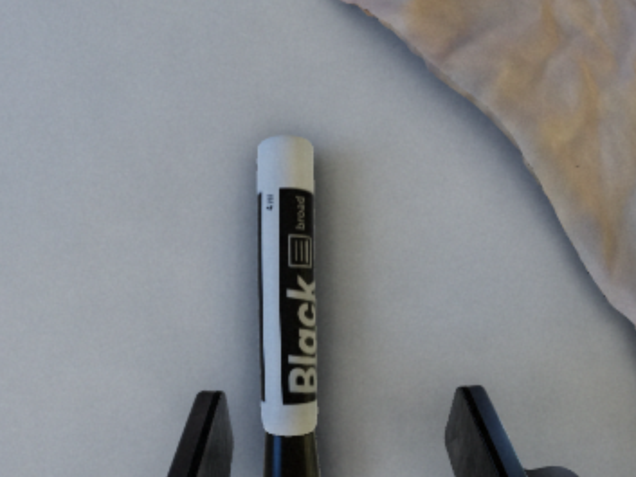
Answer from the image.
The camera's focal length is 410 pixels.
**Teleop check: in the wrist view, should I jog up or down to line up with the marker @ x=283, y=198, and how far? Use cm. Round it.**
Target offset 4 centimeters up.

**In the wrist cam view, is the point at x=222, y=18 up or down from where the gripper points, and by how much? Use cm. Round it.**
Offset is 11 centimeters up.

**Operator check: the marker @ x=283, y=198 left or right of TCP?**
Hmm, left.

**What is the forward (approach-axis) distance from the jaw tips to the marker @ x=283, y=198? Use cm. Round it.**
Around 4 centimeters to go.

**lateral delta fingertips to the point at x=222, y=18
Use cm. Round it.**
About 5 centimeters to the left, I think.

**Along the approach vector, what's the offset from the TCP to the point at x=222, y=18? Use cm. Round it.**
About 10 centimeters along the axis.

